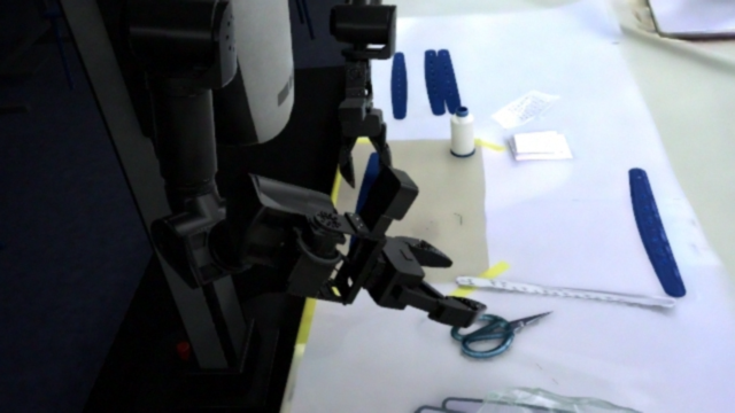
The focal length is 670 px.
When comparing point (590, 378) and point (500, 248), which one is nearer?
point (590, 378)

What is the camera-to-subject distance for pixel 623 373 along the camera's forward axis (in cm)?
104.6

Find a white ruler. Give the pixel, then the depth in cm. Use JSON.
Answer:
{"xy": [564, 290], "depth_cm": 119.3}

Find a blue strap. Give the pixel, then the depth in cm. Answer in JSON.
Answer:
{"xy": [431, 55], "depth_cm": 200.7}

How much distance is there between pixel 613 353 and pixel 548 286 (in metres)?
0.17

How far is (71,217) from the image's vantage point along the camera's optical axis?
2.85 meters

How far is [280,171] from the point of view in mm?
2962

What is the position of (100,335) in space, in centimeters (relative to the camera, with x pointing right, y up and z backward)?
(-90.5, -43.8, -228.1)

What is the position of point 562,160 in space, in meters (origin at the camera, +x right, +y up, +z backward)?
(0.439, 0.105, -1.518)

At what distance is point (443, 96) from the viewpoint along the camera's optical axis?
179.9cm

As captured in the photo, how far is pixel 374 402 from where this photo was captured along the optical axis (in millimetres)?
1048

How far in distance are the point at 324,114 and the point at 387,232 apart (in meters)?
2.04

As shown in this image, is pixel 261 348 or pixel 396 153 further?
pixel 261 348

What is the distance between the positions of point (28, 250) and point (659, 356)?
2.45 metres

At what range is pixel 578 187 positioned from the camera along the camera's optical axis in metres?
1.43

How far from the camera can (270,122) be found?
45.29 inches

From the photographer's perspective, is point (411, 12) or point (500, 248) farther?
point (411, 12)

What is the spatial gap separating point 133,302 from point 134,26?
5.569 ft

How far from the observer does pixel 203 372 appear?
158.9 centimetres

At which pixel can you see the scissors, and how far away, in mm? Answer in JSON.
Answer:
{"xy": [479, 336], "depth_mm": 1120}

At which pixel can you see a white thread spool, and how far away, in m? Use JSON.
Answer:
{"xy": [465, 131], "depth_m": 1.521}
